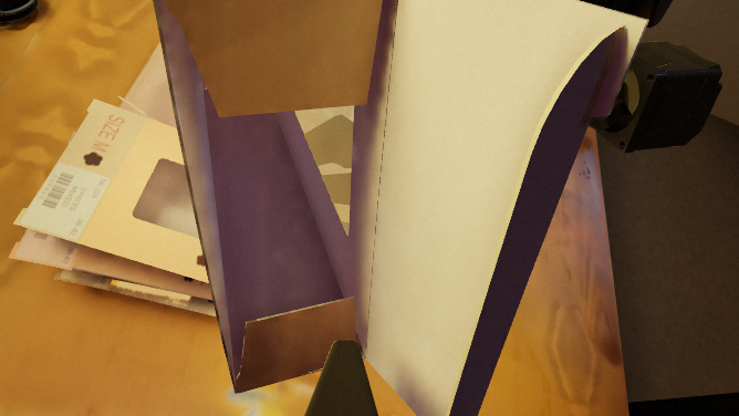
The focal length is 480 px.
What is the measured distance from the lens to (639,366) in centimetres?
149.4

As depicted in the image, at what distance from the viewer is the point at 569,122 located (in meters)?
0.050

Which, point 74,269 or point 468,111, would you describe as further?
point 74,269

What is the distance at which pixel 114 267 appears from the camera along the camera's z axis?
30.0 centimetres

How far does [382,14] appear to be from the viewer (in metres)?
0.078

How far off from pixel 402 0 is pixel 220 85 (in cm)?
3.0

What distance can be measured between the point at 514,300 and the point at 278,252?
3.90 inches

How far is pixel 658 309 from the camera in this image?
163.0 cm

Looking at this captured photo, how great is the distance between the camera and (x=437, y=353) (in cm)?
9.6

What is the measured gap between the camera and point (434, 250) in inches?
3.35

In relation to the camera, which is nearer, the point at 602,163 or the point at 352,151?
the point at 352,151

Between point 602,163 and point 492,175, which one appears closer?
point 492,175

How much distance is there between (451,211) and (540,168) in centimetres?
2.8

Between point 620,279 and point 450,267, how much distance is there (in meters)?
1.762

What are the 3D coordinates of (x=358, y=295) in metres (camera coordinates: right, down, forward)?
(-0.003, 0.022, 0.121)

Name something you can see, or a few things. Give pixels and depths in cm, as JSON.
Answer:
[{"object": "beige window box", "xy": [339, 124], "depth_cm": 11.6}]

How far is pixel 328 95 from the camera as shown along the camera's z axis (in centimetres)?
8.0

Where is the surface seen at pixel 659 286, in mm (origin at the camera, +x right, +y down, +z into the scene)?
(1008, 271, 1679)
